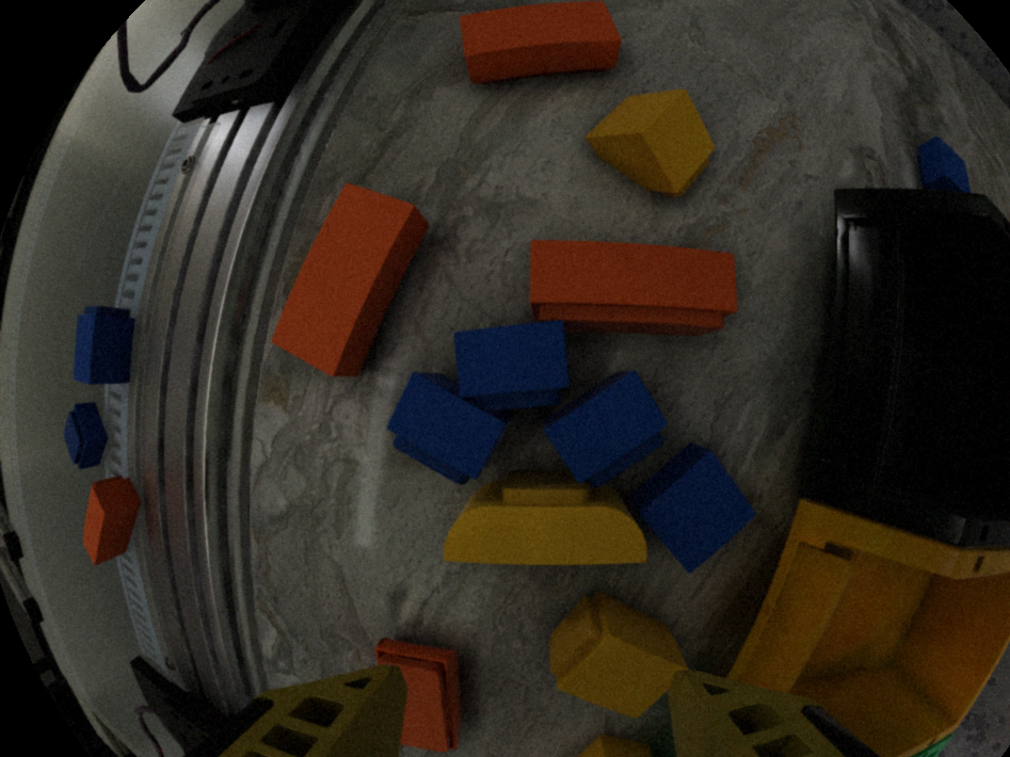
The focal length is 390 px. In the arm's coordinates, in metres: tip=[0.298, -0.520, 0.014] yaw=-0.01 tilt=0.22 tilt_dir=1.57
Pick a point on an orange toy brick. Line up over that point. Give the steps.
Orange toy brick: pixel (362, 248)
Where the gripper would land: (540, 577)
Error right in the image ~ -0.059 m
Error up in the image ~ 0.123 m
Image right, in the arm's axes = (cos(yaw), sin(yaw)) = (cos(-0.01), sin(-0.01)) = (1.000, -0.010)
Image up, in the arm's axes = (-sin(yaw), cos(yaw)) = (0.010, 1.000)
Move = error right * image right + error up * image up = -0.059 * (1.000, -0.010) + 0.123 * (0.010, 1.000) = (-0.058, 0.124) m
New position = tip + move = (0.298, -0.520) + (-0.058, 0.124) = (0.240, -0.396) m
Length of the move = sqrt((-0.058)**2 + 0.124**2) = 0.137 m
Lined up before the move (within 0.02 m)? 0.137 >= 0.02, so no
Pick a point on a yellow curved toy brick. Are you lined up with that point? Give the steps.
Yellow curved toy brick: pixel (547, 511)
Where the gripper would land: (540, 577)
Error right in the image ~ 0.003 m
Error up in the image ~ 0.040 m
Image right, in the arm's axes = (cos(yaw), sin(yaw)) = (cos(-0.01), sin(-0.01)) = (1.000, -0.010)
Image up, in the arm's axes = (-sin(yaw), cos(yaw)) = (0.010, 1.000)
Move = error right * image right + error up * image up = 0.003 * (1.000, -0.010) + 0.040 * (0.010, 1.000) = (0.003, 0.040) m
New position = tip + move = (0.298, -0.520) + (0.003, 0.040) = (0.301, -0.480) m
Length of the move = sqrt(0.003**2 + 0.040**2) = 0.040 m
Lined up (within 0.02 m)? 0.040 >= 0.02, so no
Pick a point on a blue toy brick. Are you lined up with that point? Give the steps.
Blue toy brick: pixel (683, 510)
Where the gripper would land: (540, 577)
Error right in the image ~ 0.048 m
Error up in the image ~ 0.036 m
Image right, in the arm's axes = (cos(yaw), sin(yaw)) = (cos(-0.01), sin(-0.01)) = (1.000, -0.010)
Image up, in the arm's axes = (-sin(yaw), cos(yaw)) = (0.010, 1.000)
Move = error right * image right + error up * image up = 0.048 * (1.000, -0.010) + 0.036 * (0.010, 1.000) = (0.048, 0.036) m
New position = tip + move = (0.298, -0.520) + (0.048, 0.036) = (0.346, -0.484) m
Length of the move = sqrt(0.048**2 + 0.036**2) = 0.060 m
Lined up (within 0.02 m)? 0.060 >= 0.02, so no
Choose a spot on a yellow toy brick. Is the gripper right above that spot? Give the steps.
Yellow toy brick: pixel (604, 630)
Where the gripper would land: (540, 577)
Error right in the image ~ 0.023 m
Error up in the image ~ -0.008 m
Image right, in the arm's axes = (cos(yaw), sin(yaw)) = (cos(-0.01), sin(-0.01)) = (1.000, -0.010)
Image up, in the arm's axes = (-sin(yaw), cos(yaw)) = (0.010, 1.000)
Move = error right * image right + error up * image up = 0.023 * (1.000, -0.010) + (-0.008) * (0.010, 1.000) = (0.023, -0.008) m
New position = tip + move = (0.298, -0.520) + (0.023, -0.008) = (0.321, -0.528) m
Length of the move = sqrt(0.023**2 + (-0.008)**2) = 0.024 m
Lined up (within 0.02 m)? 0.024 >= 0.02, so no
